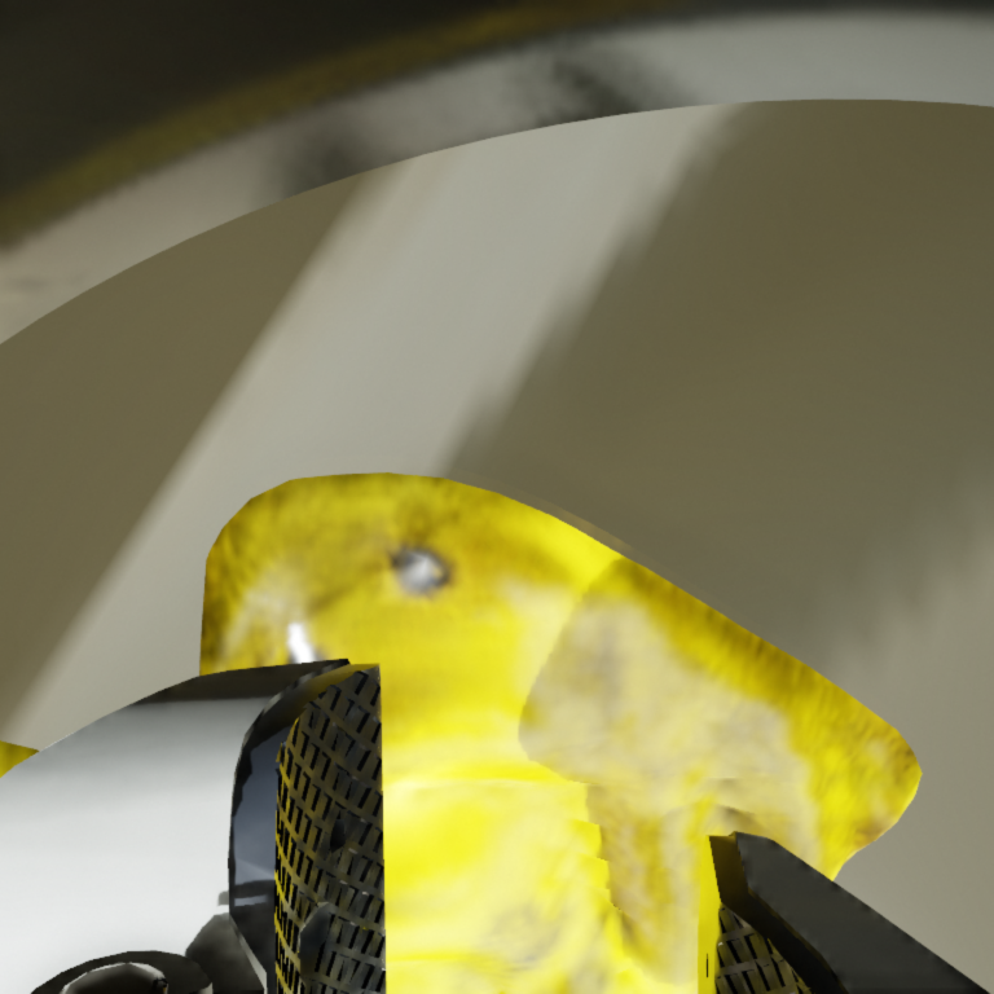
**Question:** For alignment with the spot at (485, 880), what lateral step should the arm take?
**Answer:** left 6 mm

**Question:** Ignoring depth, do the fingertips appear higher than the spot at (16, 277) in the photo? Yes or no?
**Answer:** no

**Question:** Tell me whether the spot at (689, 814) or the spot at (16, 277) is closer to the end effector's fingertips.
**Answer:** the spot at (689, 814)

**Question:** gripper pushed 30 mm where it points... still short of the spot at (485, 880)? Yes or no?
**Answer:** no

